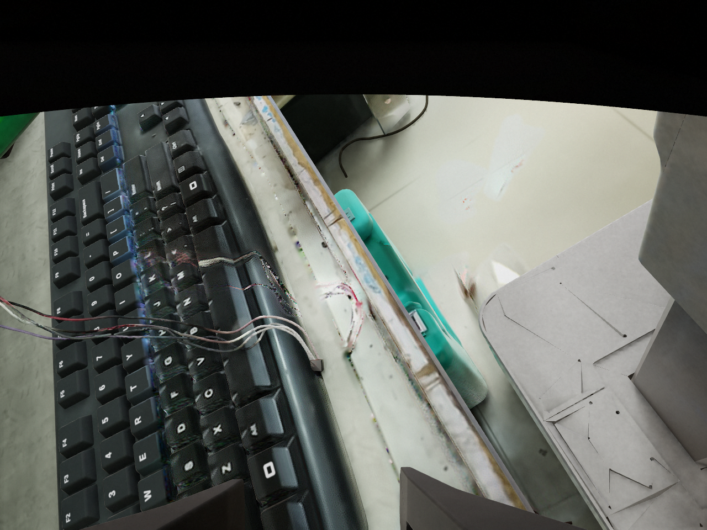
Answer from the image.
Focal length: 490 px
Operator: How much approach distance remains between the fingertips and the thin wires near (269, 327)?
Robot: 129 millimeters in the pointing direction.
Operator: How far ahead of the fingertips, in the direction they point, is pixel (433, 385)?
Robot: Close to 88 millimeters.
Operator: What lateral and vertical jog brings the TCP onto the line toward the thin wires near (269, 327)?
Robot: It needs 35 millimeters to the left and 14 millimeters up.
